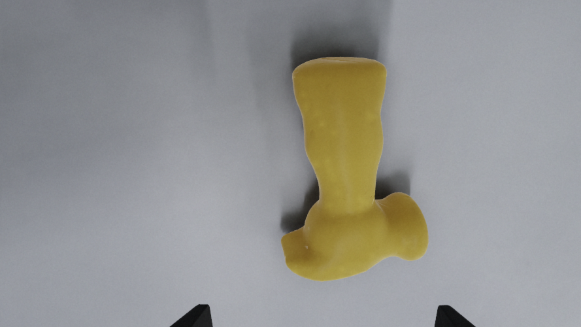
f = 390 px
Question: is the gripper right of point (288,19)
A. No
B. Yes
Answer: B

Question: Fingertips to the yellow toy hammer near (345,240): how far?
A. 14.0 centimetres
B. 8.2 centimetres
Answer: B

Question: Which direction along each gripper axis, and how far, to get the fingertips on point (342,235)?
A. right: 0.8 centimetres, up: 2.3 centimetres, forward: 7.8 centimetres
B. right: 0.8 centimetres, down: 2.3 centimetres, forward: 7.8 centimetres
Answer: B

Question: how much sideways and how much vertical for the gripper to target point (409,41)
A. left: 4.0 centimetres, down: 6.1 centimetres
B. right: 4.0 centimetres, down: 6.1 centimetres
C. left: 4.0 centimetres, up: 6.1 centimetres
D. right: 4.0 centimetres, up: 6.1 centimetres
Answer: D

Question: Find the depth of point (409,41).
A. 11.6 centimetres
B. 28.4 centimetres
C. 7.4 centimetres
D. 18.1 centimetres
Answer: D

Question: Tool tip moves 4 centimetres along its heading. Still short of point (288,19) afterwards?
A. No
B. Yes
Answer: B

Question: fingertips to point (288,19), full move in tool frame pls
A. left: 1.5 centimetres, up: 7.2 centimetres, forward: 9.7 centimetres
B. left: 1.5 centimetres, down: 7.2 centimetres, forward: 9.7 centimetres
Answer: A

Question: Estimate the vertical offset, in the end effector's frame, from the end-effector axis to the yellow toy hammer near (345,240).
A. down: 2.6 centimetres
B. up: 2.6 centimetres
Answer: A

